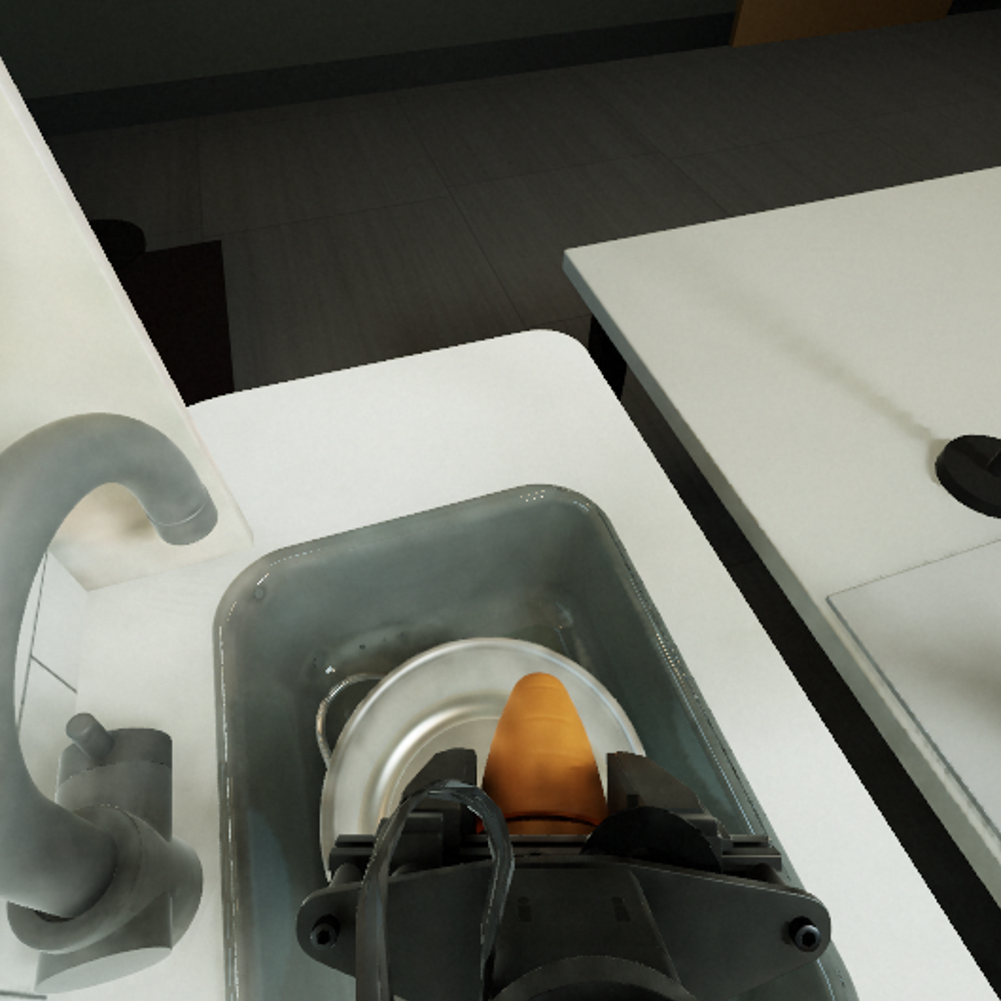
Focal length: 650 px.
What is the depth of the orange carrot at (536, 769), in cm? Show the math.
Real size ≈ 4.1 cm
Endpoints: (514, 686), (551, 821)
Size in pixels = √((551 − 514)² + (821 − 686)²) = 140 px
Depth = focal length × real size / size in pixels = 650 × 4.1 / 140 = 19.0 cm
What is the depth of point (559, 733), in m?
0.182
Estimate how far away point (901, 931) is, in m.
0.205
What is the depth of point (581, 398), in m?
0.362
